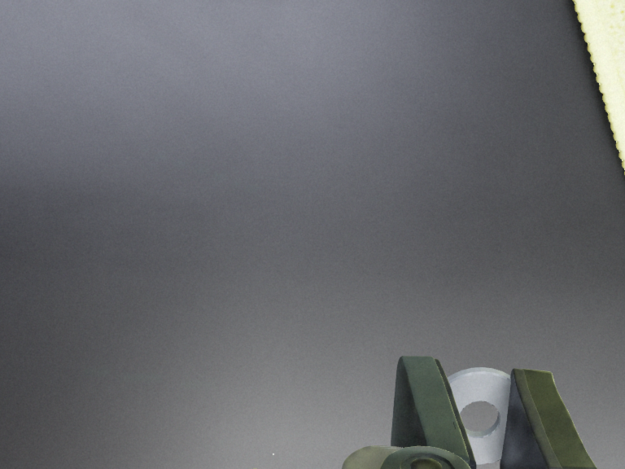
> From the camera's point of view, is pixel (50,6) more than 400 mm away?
no
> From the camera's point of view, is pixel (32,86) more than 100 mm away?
yes
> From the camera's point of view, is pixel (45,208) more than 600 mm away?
no
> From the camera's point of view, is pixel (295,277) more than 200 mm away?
yes
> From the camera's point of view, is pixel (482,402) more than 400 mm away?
no
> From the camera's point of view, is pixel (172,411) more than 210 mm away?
yes
